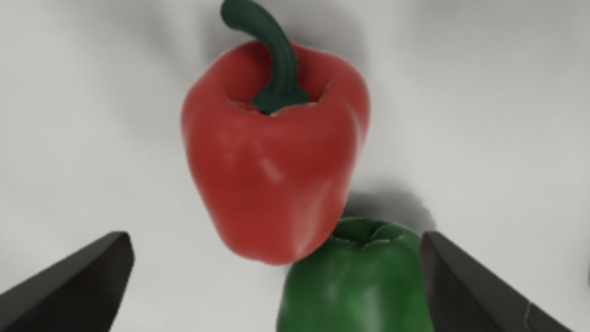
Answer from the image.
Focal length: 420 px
<question>Give me the in-plane correction for aiming the gripper at the red bell pepper at [285, 139].
[A] 0.00 metres to the right / 0.03 metres down [B] 0.00 metres to the right / 0.03 metres up</question>
<answer>B</answer>
<question>How far do I shift left or right to line up with the surface at [523, 212]?
[A] 0.11 metres to the left [B] 0.11 metres to the right</question>
<answer>B</answer>
<question>What distance along the pointing axis separates the jaws from the red bell pepper at [285, 139]? Measure in meters.</question>
<answer>0.01 metres</answer>
<question>How far must the end effector move forward until its tips are level with the surface at [523, 212]?
[A] 0.06 metres [B] 0.02 metres [C] 0.08 metres [D] 0.04 metres</question>
<answer>C</answer>
